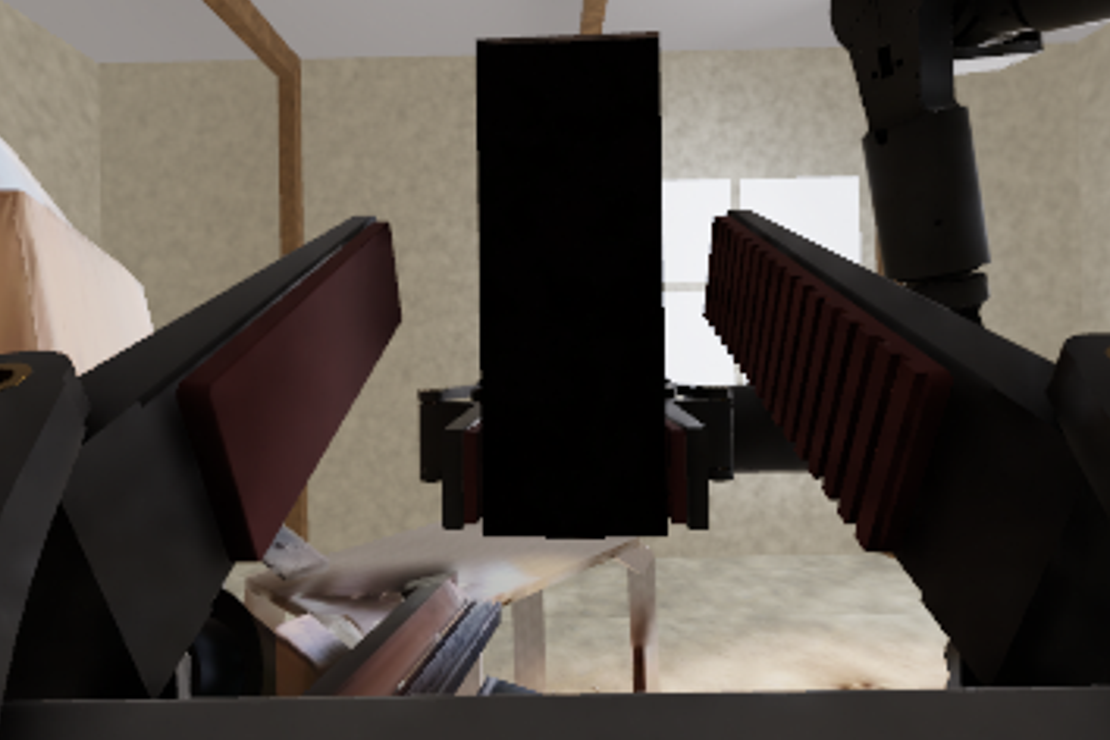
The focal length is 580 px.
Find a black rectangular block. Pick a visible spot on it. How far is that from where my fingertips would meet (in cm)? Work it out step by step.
Where the fingertips would meet: pixel (551, 262), depth ~ 12.3 cm
Black rectangular block: pixel (603, 277), depth ~ 14.1 cm
Forward = object depth - fingertip depth = 14.1 - 12.3 = 1.8 cm
Right of the fingertips ~ 1.3 cm
Down from the fingertips ~ 0.1 cm
Total distance = sqrt(forward**2 + right**2 + down**2) = sqrt(1.8**2 + 1.3**2 + 0.1**2) = 2.2 cm
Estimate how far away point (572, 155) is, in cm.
14.2
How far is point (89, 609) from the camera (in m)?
0.043
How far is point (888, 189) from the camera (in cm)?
46.1
